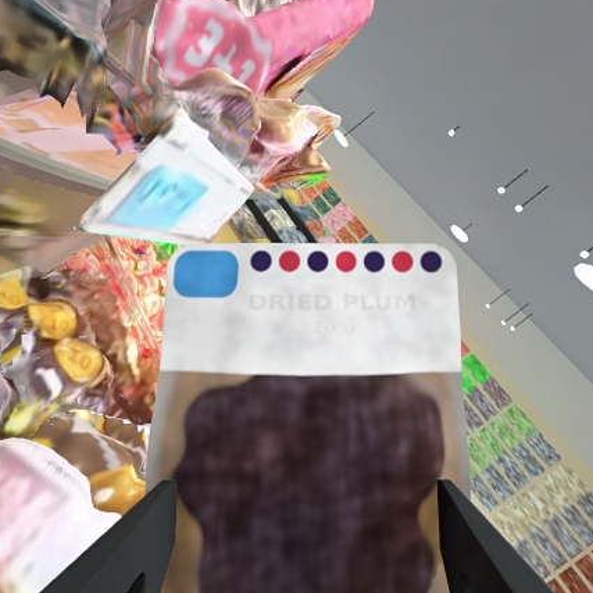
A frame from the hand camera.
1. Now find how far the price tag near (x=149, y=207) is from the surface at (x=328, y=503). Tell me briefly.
About 11.1 centimetres, straight-line.
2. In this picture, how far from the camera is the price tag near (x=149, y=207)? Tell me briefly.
Close to 12.0 centimetres.
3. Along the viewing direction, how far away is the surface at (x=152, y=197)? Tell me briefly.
Its depth is about 11.7 centimetres.
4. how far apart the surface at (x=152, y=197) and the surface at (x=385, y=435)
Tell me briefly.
I'd say 11.0 centimetres.
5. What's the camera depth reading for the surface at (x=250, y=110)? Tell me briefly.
Maybe 11.2 centimetres.
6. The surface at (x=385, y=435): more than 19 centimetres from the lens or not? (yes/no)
No.
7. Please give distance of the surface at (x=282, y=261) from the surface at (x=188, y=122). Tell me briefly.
Roughly 6.1 centimetres.
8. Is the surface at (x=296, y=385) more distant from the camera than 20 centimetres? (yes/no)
No.
